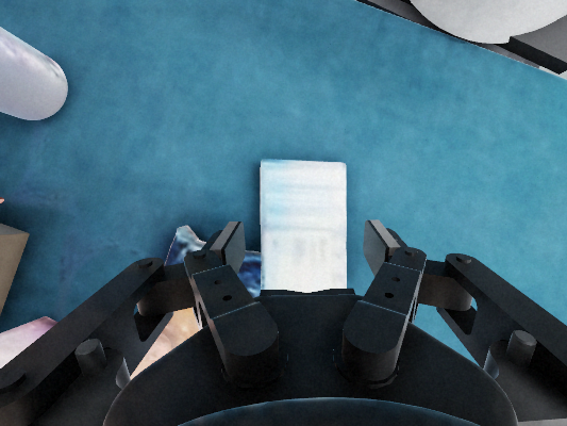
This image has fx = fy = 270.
The estimated depth of the flat pack @ (314, 192) from the camera is 0.167m.
In camera coordinates, pixel (287, 184) has a depth of 0.168m.
Of the two, pixel (228, 296) and pixel (547, 54), the one nearest the camera is pixel (228, 296).
From where the picture was taken, pixel (190, 47) is about 0.191m away.
Pixel (268, 64) lies at roughly 0.187m from the camera.
